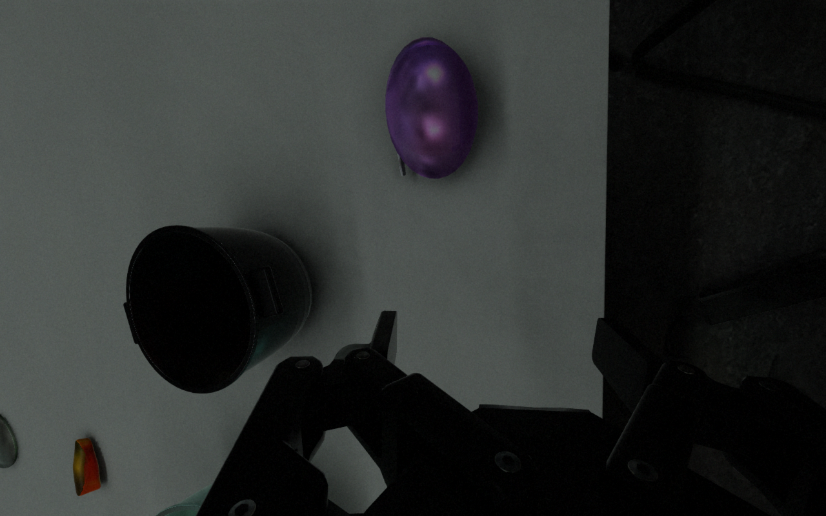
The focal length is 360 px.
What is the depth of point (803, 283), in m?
0.780
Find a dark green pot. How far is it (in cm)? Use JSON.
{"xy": [213, 337], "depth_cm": 31.0}
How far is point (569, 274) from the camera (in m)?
0.252
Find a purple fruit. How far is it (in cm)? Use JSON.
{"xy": [432, 133], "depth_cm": 20.5}
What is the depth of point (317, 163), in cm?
29.3
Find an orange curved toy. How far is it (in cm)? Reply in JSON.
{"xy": [84, 462], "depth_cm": 42.5}
